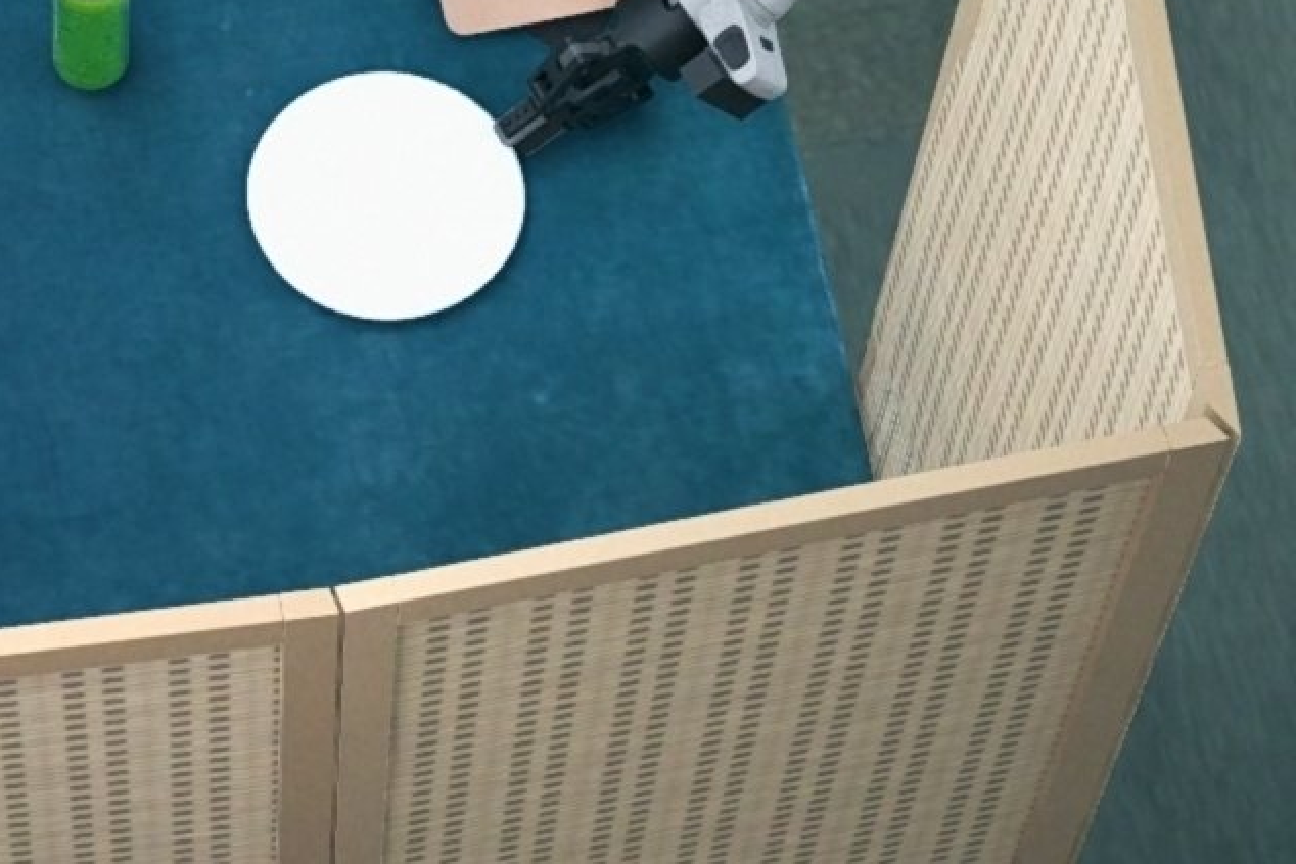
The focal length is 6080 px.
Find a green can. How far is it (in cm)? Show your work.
Pixel: (84, 43)
Opposite edges: (53, 11), (128, 11)
Size in the image = 128 - 53 = 75 px
Actual size ≈ 5.5 cm
Depth = focal length * actual size / size in the image = 6080 * 5.5 / 75 = 445.9 cm
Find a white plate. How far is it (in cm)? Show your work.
Pixel: (397, 205)
Opposite edges: (247, 195), (525, 195)
Size in the image = 525 - 247 = 278 px
Actual size ≈ 20.5 cm
Depth = focal length * actual size / size in the image = 6080 * 20.5 / 278 = 448.3 cm
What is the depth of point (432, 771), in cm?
355.4
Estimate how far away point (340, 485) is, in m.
4.405
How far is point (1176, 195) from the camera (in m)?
3.425
